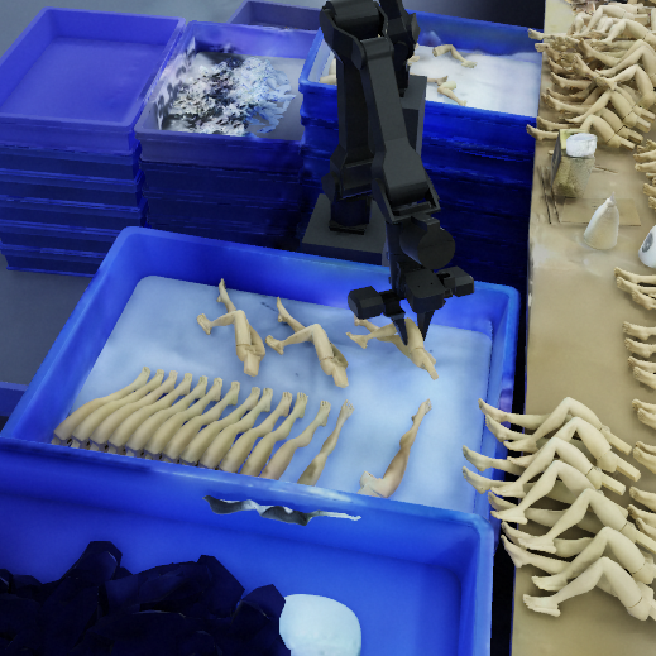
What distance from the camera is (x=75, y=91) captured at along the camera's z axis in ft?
7.77

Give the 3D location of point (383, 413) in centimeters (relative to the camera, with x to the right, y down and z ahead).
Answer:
(8.6, 13.2, 124.2)

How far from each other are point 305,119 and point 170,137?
372 mm

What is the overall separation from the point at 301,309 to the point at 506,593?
85.3cm

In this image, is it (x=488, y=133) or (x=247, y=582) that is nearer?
(x=247, y=582)

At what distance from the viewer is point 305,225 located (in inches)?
86.86

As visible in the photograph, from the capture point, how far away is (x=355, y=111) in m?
1.22

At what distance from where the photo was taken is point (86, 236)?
235.3 centimetres

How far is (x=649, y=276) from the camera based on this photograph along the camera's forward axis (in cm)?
128.3

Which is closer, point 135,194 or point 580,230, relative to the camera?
point 580,230

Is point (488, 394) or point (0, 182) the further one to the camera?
point (0, 182)

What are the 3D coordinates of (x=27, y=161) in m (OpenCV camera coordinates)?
(-0.821, -0.456, 2.196)

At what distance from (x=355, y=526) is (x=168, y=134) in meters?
1.38

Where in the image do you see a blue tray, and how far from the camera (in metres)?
[78,333], 1.247 metres

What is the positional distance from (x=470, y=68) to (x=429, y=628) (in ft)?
5.28

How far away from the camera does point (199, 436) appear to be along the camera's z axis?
3.796 feet

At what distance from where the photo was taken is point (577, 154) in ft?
4.53

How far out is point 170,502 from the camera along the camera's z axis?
1.00 meters
